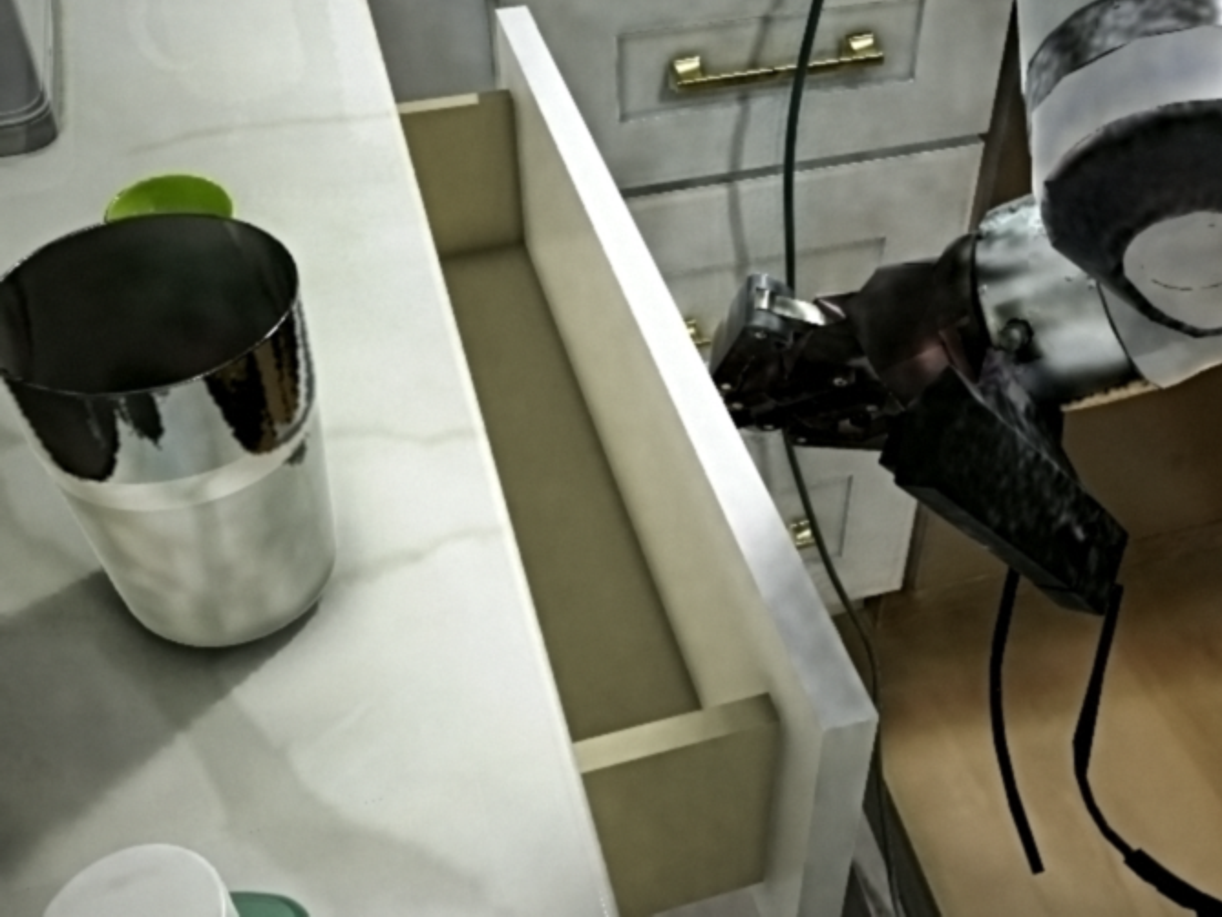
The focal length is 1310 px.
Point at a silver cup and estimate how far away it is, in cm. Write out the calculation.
Pixel: (141, 311)
Opposite edges: (127, 217), (213, 646)
Apparent size = sqrt((213 - 127)^2 + (646 - 217)^2) = 438 px
Actual size: about 10.9 cm
Depth = focal length * actual size / apparent size = 1310 * 10.9 / 438 = 32.6 cm
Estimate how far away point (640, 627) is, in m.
0.602
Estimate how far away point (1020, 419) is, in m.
0.496
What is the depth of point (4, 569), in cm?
36.0
